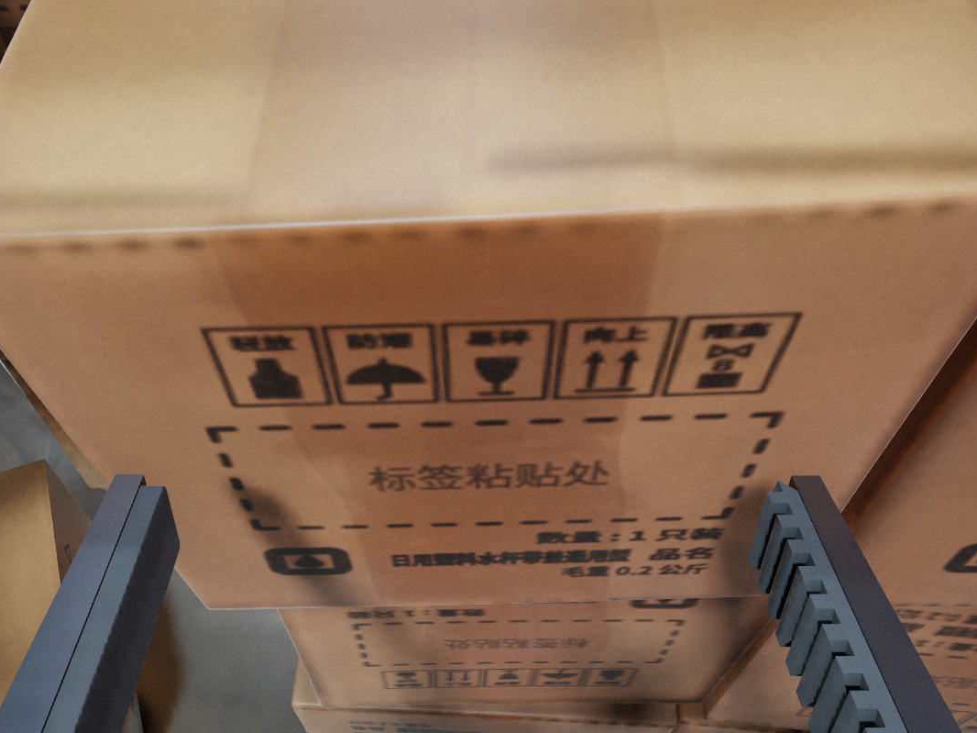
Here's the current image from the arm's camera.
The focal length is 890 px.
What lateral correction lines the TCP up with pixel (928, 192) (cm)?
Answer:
4.9 cm to the right
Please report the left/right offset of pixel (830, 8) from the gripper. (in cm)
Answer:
4.6 cm to the right
